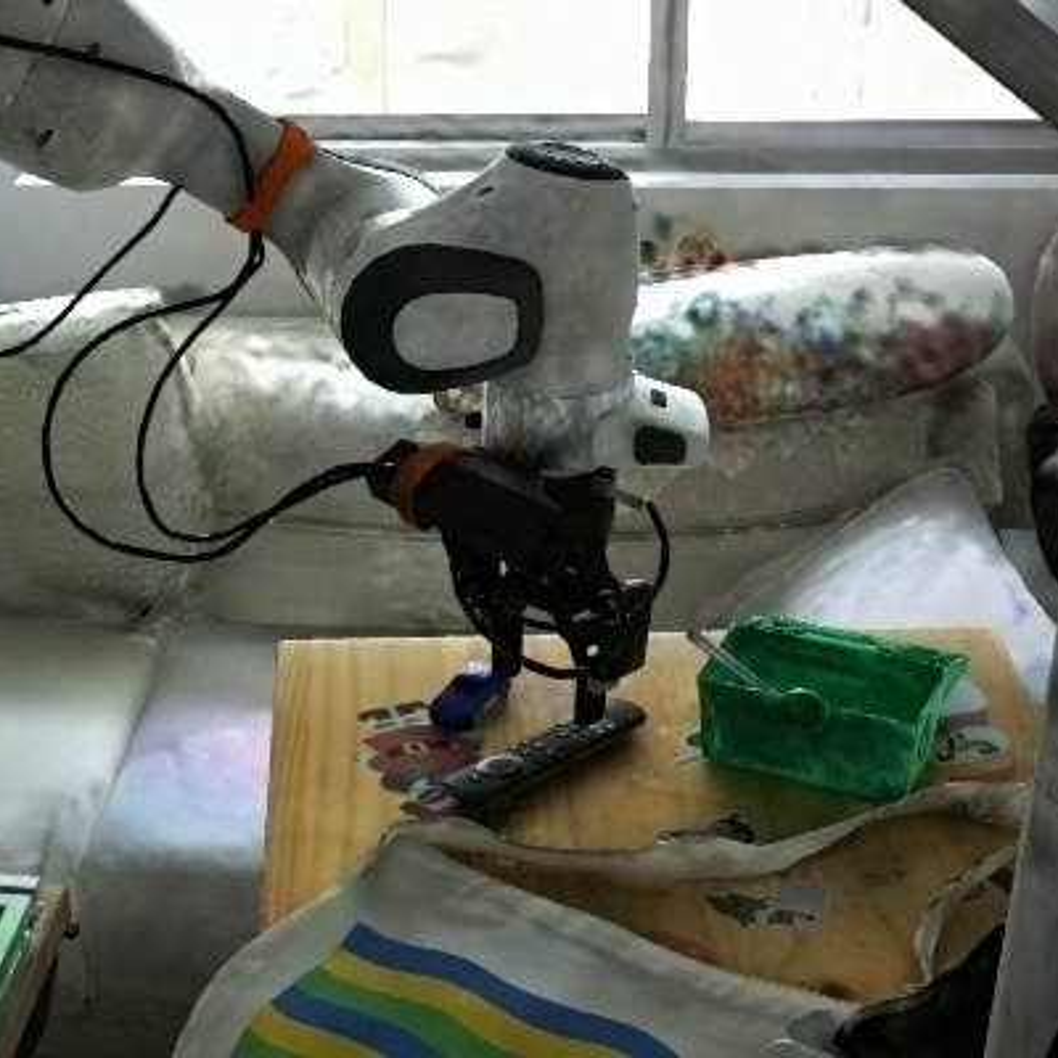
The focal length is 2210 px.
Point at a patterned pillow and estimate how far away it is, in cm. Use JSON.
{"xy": [765, 308], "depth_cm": 266.2}
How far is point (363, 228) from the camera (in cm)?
123.2
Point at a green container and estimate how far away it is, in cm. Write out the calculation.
Location: (815, 728)
Edge pixels: (695, 681), (936, 729)
Span in the image = √((936 - 695)² + (729 - 681)²) = 246 px
Real span ≈ 14.9 cm
Distance = focal length × real span / span in the image = 2210 × 14.9 / 246 = 133.9 cm
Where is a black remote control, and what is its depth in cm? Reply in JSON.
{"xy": [572, 747], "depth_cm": 139.1}
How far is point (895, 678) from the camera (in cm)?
138.8
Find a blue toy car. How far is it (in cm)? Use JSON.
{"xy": [456, 707], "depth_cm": 143.9}
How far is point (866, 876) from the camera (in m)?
1.28
